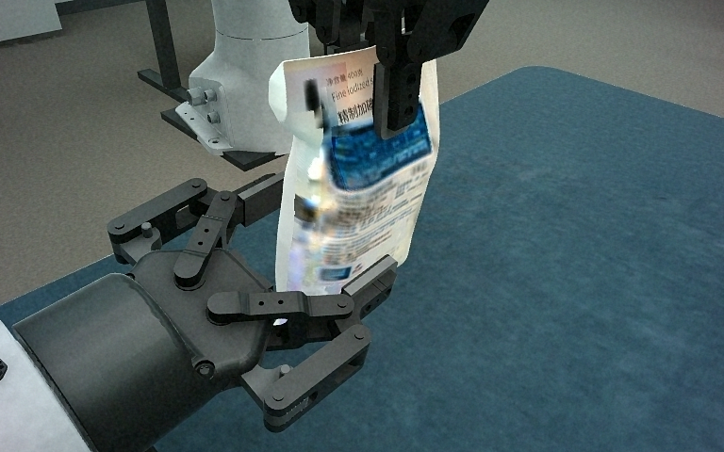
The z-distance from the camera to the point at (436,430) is 38.6 cm.
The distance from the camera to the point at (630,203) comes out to 62.1 cm.
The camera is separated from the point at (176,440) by 37.7 cm.
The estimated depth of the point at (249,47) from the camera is 62.8 cm.
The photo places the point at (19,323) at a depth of 22.2 cm.
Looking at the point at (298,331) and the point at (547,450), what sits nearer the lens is the point at (298,331).
